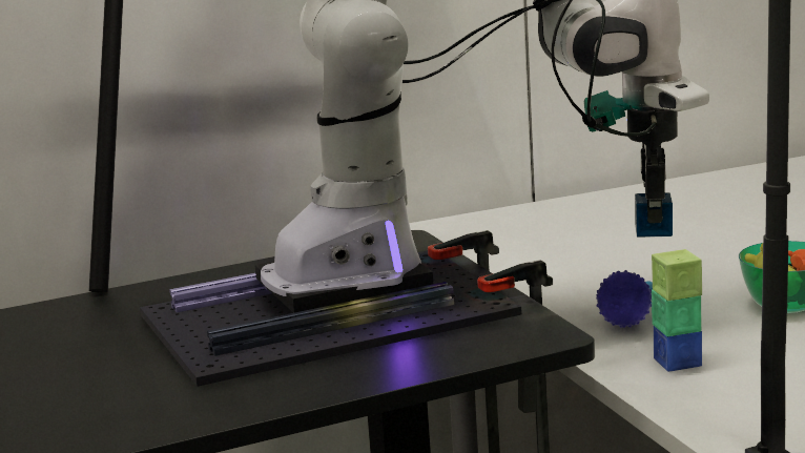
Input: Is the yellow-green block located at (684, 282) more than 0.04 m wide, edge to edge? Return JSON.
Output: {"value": true}
